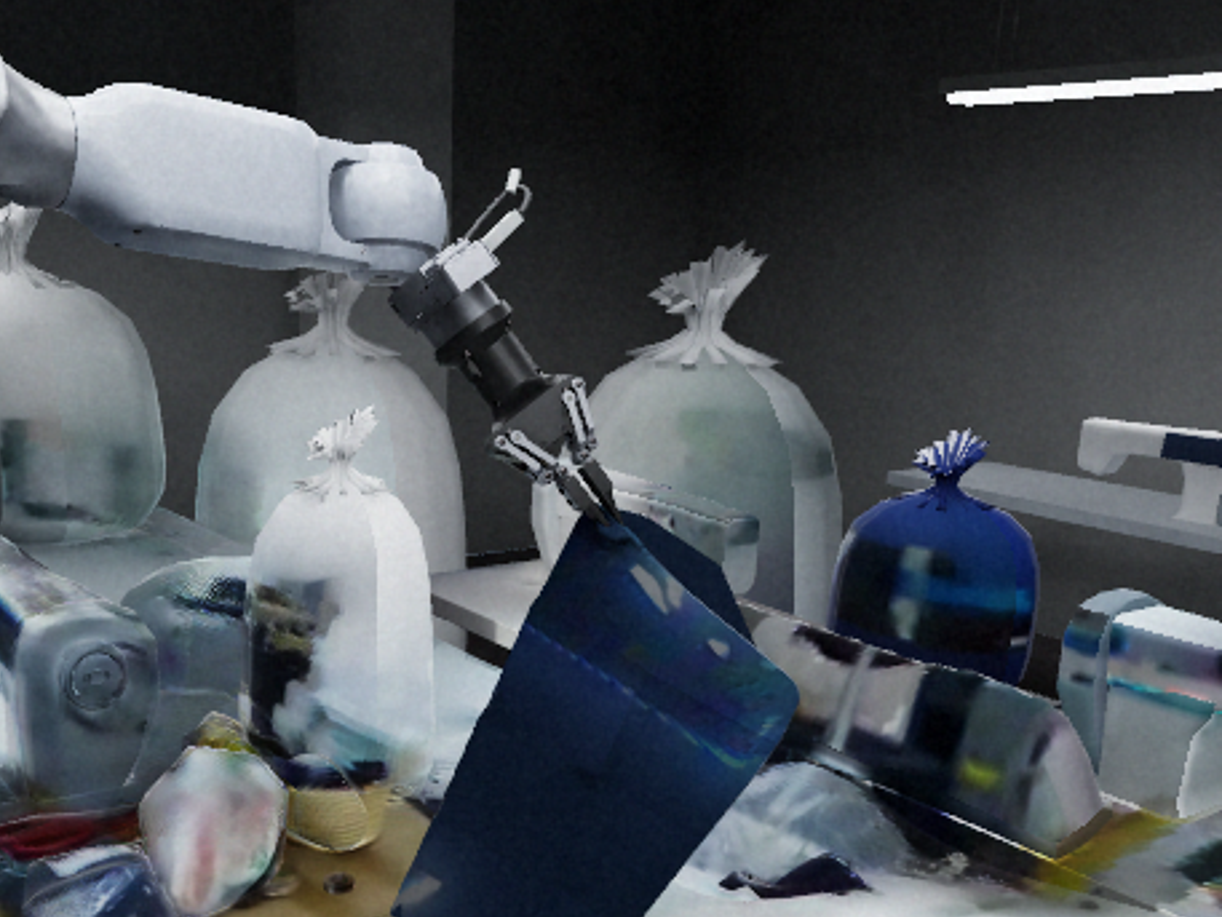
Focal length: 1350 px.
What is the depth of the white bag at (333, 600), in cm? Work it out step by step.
True size ~ 22.1 cm
Edge pixels: (246, 600), (429, 600)
Apparent size = 429 - 246 = 183 px
Depth = focal length * true size / apparent size = 1350 * 22.1 / 183 = 163.0 cm
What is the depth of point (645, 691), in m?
1.052
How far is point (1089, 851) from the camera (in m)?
1.504
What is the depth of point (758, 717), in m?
1.013
